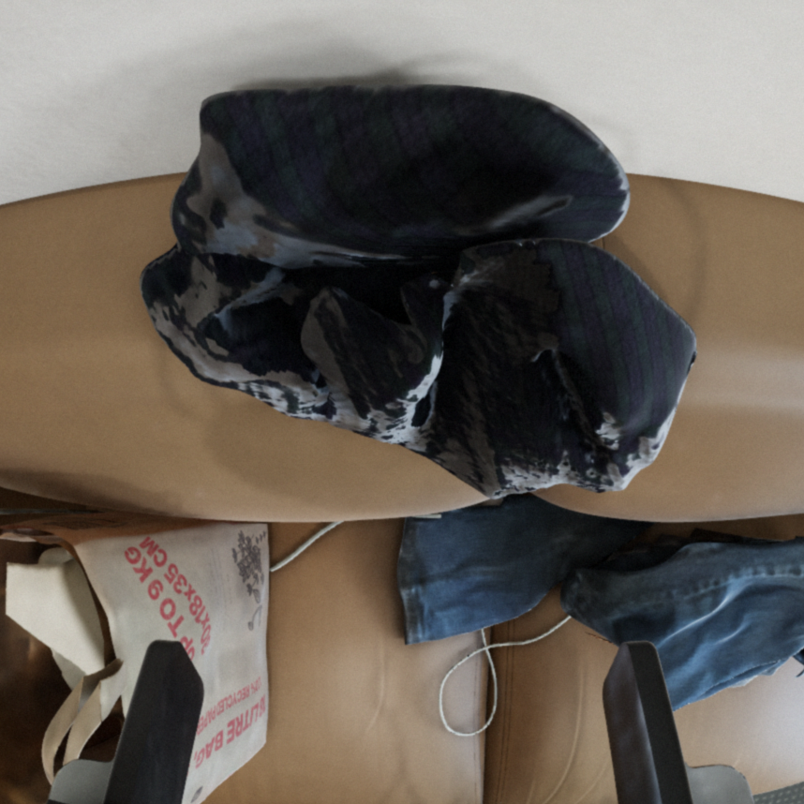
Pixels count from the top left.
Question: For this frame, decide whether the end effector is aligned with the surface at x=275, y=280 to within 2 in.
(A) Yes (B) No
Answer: (B) No

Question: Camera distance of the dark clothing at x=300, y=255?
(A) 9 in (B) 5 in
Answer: (A) 9 in

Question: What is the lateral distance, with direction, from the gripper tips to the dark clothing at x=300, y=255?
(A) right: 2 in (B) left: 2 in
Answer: (B) left: 2 in

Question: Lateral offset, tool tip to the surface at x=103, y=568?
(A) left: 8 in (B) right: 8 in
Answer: (A) left: 8 in

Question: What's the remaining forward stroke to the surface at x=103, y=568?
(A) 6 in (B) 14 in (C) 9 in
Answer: (A) 6 in

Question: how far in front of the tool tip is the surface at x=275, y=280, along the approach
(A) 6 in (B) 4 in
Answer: (A) 6 in

